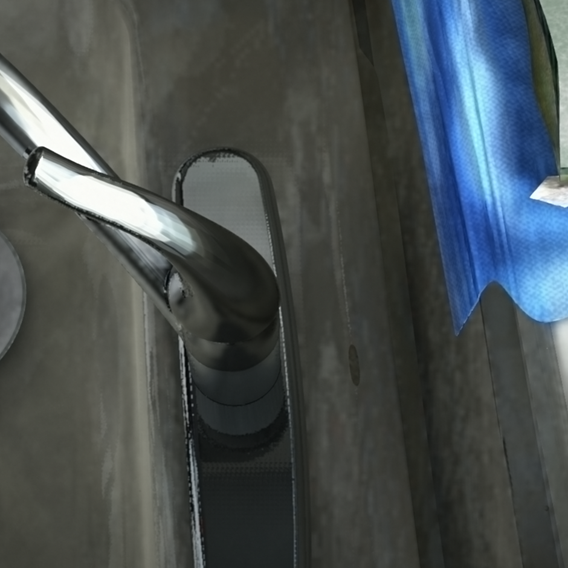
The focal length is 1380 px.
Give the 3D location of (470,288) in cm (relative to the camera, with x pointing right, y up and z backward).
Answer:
(5.9, -0.1, -43.6)

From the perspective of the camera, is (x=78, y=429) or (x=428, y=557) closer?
(x=428, y=557)

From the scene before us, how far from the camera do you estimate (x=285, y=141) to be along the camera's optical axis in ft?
2.476

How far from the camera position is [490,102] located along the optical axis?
1.501ft

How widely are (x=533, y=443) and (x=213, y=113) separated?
0.277 m

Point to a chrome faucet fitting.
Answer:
[205,271]

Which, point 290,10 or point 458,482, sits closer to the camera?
point 458,482

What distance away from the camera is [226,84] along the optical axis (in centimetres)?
77.1

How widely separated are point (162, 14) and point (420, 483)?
0.308 metres

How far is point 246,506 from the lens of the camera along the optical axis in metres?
0.652

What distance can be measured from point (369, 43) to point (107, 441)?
29.7 centimetres

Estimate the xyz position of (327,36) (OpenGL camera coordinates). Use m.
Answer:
(0.025, 0.139, -0.778)

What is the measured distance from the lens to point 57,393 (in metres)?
0.896

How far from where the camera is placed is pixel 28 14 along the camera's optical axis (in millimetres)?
839

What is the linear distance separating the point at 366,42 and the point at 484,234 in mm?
373

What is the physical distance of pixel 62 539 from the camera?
2.805ft

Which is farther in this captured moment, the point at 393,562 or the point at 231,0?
the point at 231,0

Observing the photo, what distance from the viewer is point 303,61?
30.39 inches
